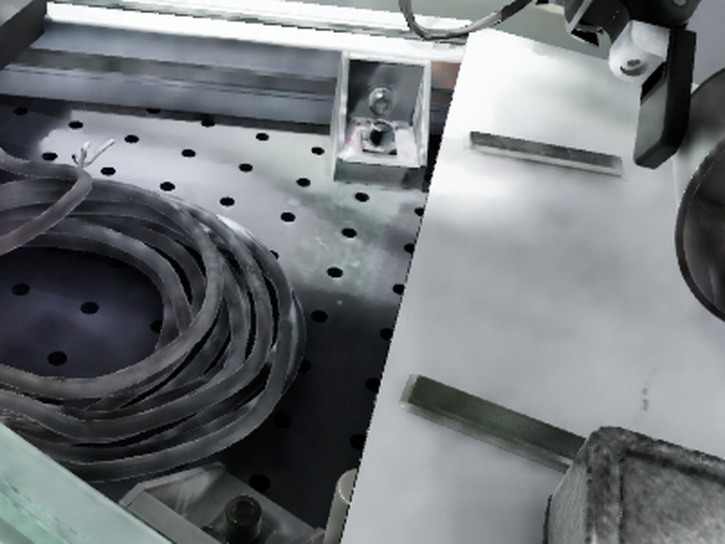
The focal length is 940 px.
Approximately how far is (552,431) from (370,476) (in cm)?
5.2

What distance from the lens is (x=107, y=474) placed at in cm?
24.9

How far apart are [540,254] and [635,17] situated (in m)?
0.08

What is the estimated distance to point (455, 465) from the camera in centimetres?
23.8

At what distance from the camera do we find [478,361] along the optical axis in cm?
26.7

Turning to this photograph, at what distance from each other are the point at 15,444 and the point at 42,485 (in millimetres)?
15

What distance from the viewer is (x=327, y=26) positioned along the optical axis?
427 mm

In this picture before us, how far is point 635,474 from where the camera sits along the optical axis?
0.689ft

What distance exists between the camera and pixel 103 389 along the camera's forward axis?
267mm

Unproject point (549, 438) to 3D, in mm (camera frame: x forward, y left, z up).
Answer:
(246, -48, -43)

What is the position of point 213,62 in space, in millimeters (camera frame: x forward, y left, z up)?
(405, 64, 90)

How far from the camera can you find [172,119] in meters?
0.41

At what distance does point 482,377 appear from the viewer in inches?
10.33

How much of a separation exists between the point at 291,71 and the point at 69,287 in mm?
144

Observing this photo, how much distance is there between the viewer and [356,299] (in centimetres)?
34.6

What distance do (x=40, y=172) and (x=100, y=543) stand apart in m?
0.16

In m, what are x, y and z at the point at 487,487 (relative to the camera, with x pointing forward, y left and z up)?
(0.235, -0.031, -0.054)
